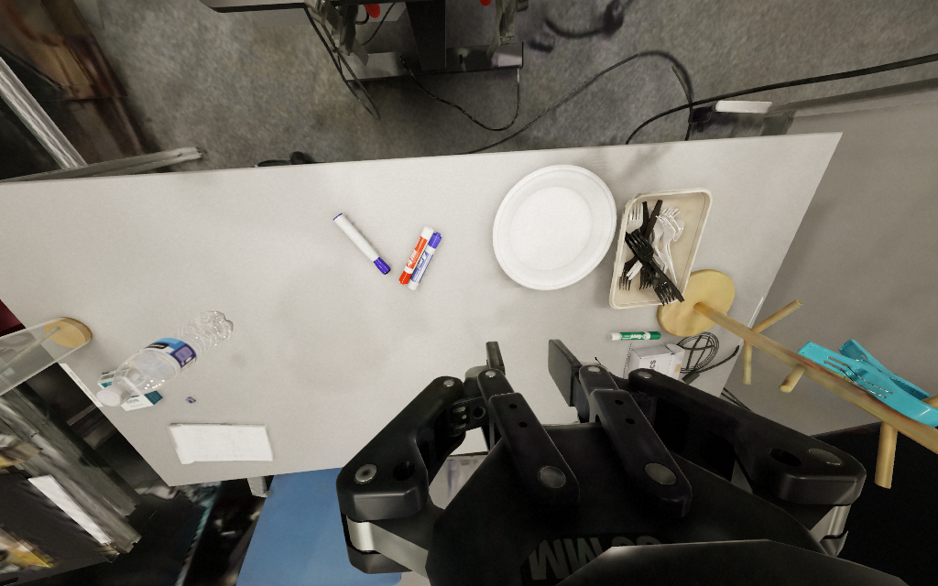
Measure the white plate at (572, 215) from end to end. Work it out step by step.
Real span ≈ 22.4 cm
Opposite edges: (554, 164), (554, 289)
Span in pixels = 289 - 164 = 125 px
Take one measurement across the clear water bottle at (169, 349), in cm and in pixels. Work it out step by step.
Real span ≈ 6.4 cm
Opposite edges: (161, 337), (184, 371)
Span in pixels = √((184 - 161)² + (371 - 337)²) = 41 px
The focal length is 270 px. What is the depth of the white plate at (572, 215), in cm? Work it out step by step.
Distance from the camera = focal length · real span / span in pixels = 270 · 22.4 / 125 = 48.4 cm
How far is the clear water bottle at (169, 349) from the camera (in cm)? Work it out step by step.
Distance from the camera = focal length · real span / span in pixels = 270 · 6.4 / 41 = 42.1 cm
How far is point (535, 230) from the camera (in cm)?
51.3
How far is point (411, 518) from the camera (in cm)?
6.9
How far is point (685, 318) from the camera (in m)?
0.615
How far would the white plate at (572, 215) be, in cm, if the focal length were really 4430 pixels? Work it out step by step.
Distance from the camera = focal length · real span / span in pixels = 4430 · 22.4 / 125 = 793.9 cm
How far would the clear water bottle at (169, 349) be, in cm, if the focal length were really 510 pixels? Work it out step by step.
Distance from the camera = focal length · real span / span in pixels = 510 · 6.4 / 41 = 79.6 cm
